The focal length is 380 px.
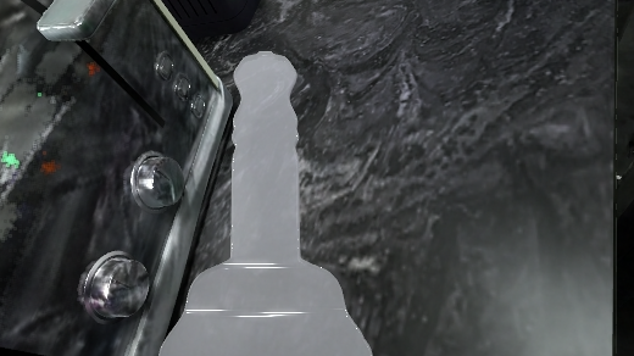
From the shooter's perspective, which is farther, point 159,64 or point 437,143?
point 437,143

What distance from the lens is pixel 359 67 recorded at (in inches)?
10.75

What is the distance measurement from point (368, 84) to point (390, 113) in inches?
1.24

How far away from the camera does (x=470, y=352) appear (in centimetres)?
16.5

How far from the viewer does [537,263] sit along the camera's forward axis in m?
0.18

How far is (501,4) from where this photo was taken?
0.27 metres

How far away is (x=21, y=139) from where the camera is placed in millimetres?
131

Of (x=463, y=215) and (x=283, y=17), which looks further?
(x=283, y=17)

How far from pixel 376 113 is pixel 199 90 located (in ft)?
0.38

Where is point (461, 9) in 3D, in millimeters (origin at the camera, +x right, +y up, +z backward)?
(98, 116, -275)

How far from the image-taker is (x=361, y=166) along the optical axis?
229 millimetres

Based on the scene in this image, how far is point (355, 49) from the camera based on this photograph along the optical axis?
0.28m

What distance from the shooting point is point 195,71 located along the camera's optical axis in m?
0.24

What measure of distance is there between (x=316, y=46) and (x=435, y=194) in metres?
0.16

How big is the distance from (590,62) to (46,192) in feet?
0.91

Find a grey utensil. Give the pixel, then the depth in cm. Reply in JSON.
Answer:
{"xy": [294, 343], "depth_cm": 10.5}

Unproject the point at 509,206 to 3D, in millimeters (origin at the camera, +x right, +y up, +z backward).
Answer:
(91, -14, -194)

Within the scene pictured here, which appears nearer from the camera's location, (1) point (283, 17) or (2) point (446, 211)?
(2) point (446, 211)
